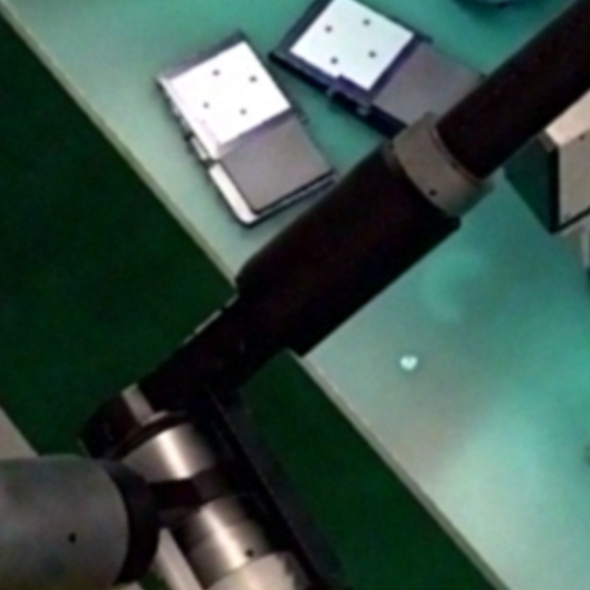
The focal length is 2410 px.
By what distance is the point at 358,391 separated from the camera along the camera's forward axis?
4.411ft

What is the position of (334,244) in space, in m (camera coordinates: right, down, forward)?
(0.018, -0.023, 1.077)

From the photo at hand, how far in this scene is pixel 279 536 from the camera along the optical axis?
3.645 feet

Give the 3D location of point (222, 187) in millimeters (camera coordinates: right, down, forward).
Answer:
(-42, -63, 1404)

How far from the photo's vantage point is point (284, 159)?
1.402 metres

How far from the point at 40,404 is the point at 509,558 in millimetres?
997

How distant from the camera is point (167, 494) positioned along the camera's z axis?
1.087 meters

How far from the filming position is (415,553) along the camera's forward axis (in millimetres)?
2117

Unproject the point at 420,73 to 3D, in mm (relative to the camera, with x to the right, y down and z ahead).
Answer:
(74, -131, 1419)

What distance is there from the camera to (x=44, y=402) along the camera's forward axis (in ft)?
7.296

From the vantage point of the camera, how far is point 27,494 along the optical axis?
998 millimetres

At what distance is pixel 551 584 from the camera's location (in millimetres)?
1281

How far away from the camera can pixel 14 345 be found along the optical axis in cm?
225.4
